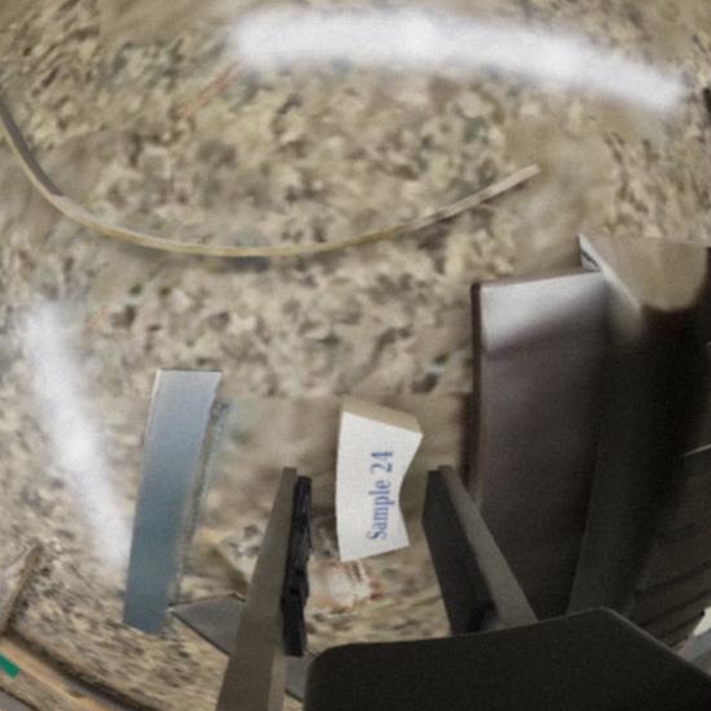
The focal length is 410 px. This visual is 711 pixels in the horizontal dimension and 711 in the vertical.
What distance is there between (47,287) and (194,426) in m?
0.07

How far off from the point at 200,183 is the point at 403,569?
0.480 feet

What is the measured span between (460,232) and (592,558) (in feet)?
0.39

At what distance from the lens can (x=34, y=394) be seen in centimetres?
11.3

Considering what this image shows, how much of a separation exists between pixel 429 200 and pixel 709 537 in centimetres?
12.7

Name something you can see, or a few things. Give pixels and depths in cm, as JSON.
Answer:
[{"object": "white block", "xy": [363, 436], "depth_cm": 10.8}, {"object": "curved tan strip", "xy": [31, 169], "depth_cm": 8.6}, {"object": "short blue-grey metal strip", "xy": [143, 602], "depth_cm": 13.9}]

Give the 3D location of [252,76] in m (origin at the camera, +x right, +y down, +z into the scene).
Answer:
(-0.026, -0.076, 0.091)

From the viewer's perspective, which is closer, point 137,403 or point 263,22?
point 263,22

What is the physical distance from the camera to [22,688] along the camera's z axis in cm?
18.6

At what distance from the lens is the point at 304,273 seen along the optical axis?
0.11 metres

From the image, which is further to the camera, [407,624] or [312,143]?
[407,624]

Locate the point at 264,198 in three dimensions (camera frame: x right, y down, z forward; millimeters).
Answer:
(-24, -42, 102)

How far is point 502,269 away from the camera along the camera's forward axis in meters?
0.11

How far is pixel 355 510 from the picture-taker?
11.5 centimetres

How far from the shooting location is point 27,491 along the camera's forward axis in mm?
124

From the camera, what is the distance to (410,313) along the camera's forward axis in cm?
11.3

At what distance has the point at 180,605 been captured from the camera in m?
0.14

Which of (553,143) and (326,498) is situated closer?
(553,143)
